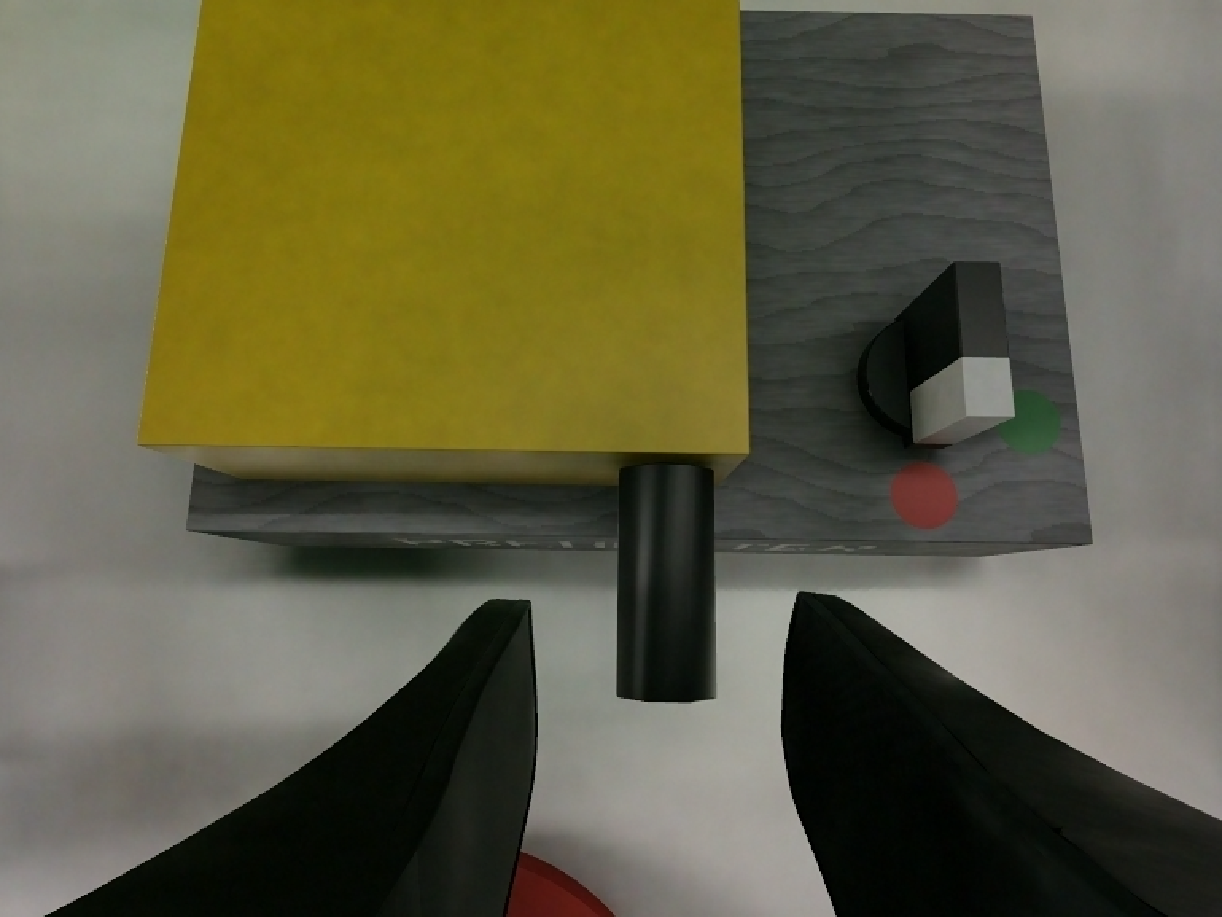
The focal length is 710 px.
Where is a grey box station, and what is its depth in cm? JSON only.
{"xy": [812, 207], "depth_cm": 14.9}
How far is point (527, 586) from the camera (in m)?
0.175
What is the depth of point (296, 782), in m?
0.052
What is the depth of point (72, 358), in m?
0.186
